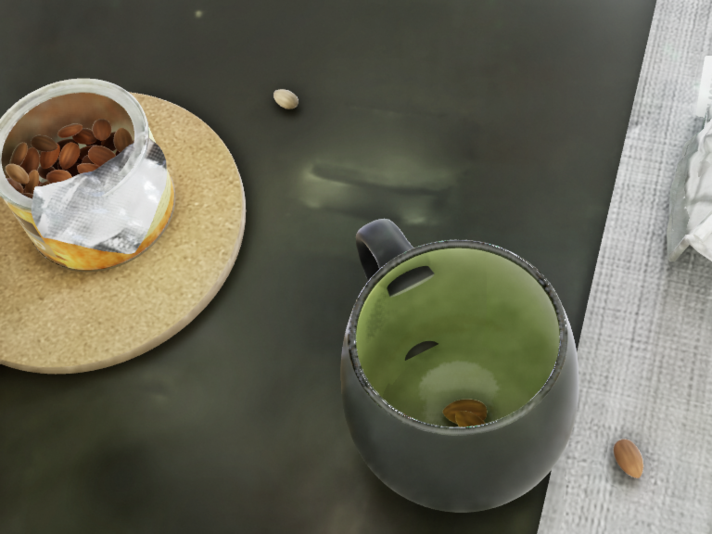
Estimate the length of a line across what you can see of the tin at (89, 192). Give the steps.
Actual size: about 10.3 cm
Edges: (41, 88), (123, 264)
Apparent size = sqrt((123 - 41)^2 + (264 - 88)^2) = 194 px
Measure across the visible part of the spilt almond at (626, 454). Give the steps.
Actual size: about 2.0 cm
Edges: (619, 439), (638, 477)
Apparent size = sqrt((638 - 619)^2 + (477 - 439)^2) = 42 px
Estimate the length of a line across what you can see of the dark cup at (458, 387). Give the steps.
Actual size: about 11.6 cm
Edges: (443, 510), (476, 241)
Apparent size = sqrt((476 - 443)^2 + (510 - 241)^2) = 271 px
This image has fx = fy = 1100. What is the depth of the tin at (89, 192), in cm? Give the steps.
Distance = focal length * actual size / apparent size = 1100 * 10.3 / 194 = 58.4 cm
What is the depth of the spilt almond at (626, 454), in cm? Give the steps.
Distance = focal length * actual size / apparent size = 1100 * 2.0 / 42 = 52.4 cm
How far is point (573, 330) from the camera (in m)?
0.561
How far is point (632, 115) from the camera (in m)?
0.620
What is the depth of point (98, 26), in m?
0.699
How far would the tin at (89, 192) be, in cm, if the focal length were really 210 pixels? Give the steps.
Distance = focal length * actual size / apparent size = 210 * 10.3 / 194 = 11.1 cm
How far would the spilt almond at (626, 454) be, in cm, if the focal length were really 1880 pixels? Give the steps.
Distance = focal length * actual size / apparent size = 1880 * 2.0 / 42 = 89.5 cm
